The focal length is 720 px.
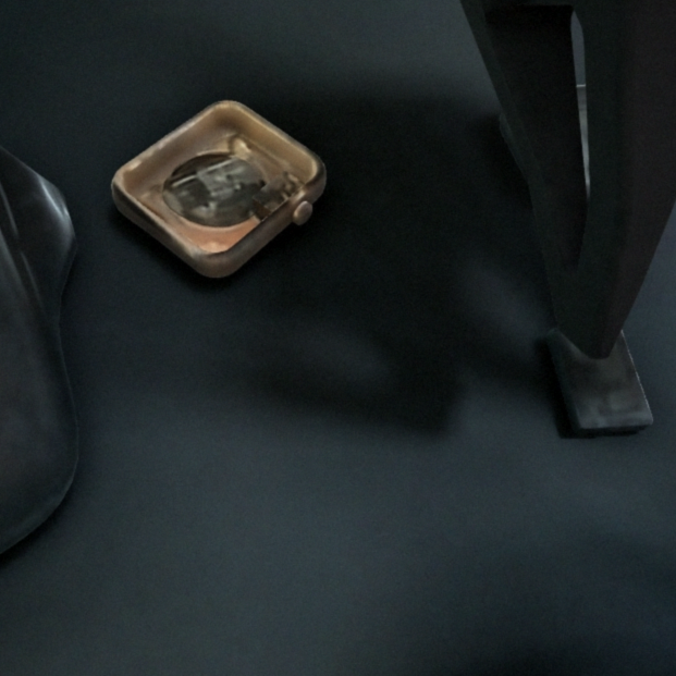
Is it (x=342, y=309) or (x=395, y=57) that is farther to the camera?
(x=395, y=57)

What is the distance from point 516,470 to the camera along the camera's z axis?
154 millimetres

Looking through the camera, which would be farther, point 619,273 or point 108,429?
point 108,429

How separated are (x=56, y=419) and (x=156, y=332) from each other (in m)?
0.035

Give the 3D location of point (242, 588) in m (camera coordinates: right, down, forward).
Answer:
(-0.018, 0.048, 0.136)

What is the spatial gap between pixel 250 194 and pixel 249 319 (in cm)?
3.4

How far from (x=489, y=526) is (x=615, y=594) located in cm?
2.8

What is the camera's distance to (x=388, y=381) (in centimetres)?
16.1

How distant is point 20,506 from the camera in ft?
0.421

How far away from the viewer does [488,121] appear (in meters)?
0.206

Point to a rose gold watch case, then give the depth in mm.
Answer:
(187, 184), 179 mm

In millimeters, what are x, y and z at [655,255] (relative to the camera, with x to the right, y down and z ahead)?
(83, -22, 187)

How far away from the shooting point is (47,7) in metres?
0.212

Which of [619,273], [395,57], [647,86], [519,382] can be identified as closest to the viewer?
[647,86]

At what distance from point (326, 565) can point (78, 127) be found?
0.130m

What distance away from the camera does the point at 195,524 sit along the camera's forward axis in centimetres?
14.1

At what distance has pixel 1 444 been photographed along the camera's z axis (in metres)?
0.125

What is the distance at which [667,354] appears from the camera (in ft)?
0.566
